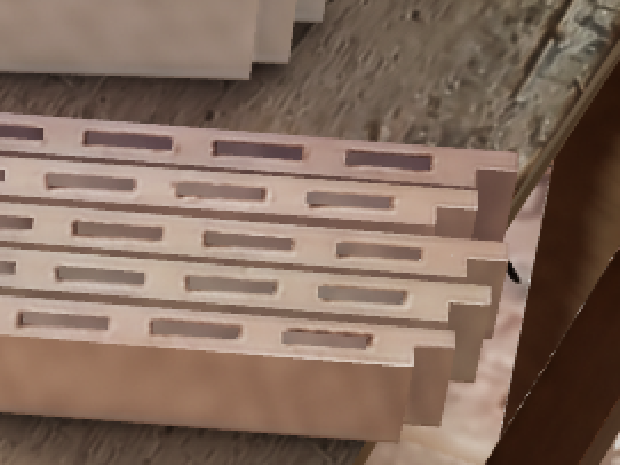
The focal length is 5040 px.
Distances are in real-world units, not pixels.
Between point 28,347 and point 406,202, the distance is 0.2 m.
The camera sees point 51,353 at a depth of 2.6 m.
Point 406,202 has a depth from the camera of 2.6 m.
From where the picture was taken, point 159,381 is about 2.6 m away.
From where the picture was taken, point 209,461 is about 2.6 m away.
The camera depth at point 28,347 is 2.6 m.
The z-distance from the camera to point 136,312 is 2.6 m.
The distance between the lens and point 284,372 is 2.6 m.
